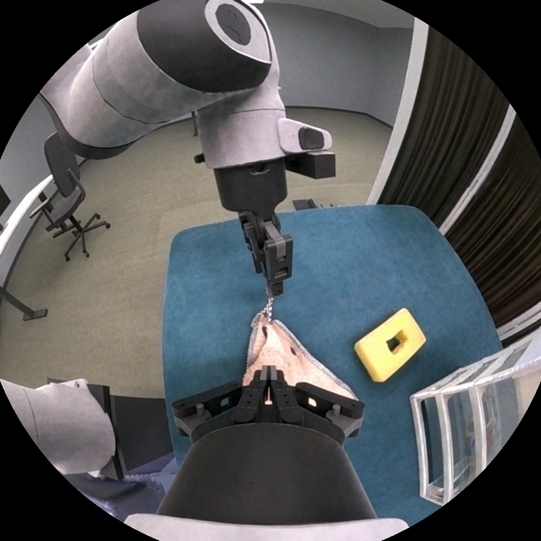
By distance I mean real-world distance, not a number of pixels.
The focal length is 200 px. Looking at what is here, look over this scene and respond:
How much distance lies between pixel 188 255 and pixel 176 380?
9.05 inches

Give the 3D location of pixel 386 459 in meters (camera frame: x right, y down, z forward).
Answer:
(0.170, 0.277, 0.164)

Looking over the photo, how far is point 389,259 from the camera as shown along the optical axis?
36.3cm

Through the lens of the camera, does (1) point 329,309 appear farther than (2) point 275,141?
Yes

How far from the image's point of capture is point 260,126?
13.6 centimetres

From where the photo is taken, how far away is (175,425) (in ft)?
0.67

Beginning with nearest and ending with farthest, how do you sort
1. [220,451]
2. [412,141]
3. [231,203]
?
[220,451]
[231,203]
[412,141]

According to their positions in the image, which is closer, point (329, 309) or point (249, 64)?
point (249, 64)

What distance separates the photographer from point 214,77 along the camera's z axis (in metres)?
0.07

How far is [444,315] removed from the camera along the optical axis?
28.8cm

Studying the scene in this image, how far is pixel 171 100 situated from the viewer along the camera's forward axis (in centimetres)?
7.0

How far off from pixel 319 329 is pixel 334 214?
0.27 m

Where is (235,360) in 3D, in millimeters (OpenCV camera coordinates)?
(-49, 128, 265)

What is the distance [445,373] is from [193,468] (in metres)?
0.40

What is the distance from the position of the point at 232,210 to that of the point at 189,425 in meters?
0.18

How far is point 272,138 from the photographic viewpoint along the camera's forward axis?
147mm

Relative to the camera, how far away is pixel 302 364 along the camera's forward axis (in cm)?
25.6

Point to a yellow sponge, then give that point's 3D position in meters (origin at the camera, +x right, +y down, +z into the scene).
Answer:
(374, 357), at (0.141, 0.118, 0.232)
